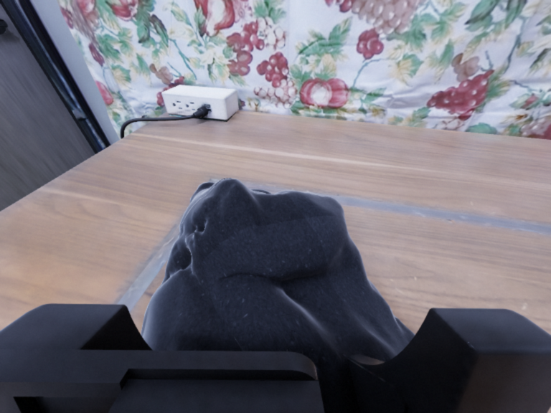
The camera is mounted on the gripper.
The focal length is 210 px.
Q: So how much further back is the spot at 125,30 than the spot at 252,373, then? Give it in m. A rough figure will do. Return JSON.
A: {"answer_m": 0.40}
Q: Compare the depth of the spot at 19,130 and the spot at 283,39. Which is farther? Return JSON.
A: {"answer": "spot at 19,130"}
Q: Judging from the image, how far is the spot at 125,30 from the white power strip box seen at 180,98? Give it in m. A rough figure will do. Return JSON.
A: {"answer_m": 0.18}
Q: Compute the depth of the white power strip box seen at 180,98 in camera coordinates. Give it in m. A rough figure will do. Return JSON.
A: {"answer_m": 0.44}
Q: I want to know how far the spot at 252,373 is from the spot at 180,110. Give it in m. A rough figure will do. Return JSON.
A: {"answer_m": 0.52}
Q: What is the depth separation between the spot at 271,179 and the spot at 180,110, the farther of the two? Give it in m. A rough figure will do. Return JSON.
A: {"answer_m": 0.15}
Q: What's the straight distance from the spot at 271,179 over to the spot at 283,39? Give it in m. A rough figure will do. Return JSON.
A: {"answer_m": 0.29}
Q: From the spot at 521,19, how far is the spot at 19,130? Give it in m. A rough figure will do. Return JSON.
A: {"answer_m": 1.86}
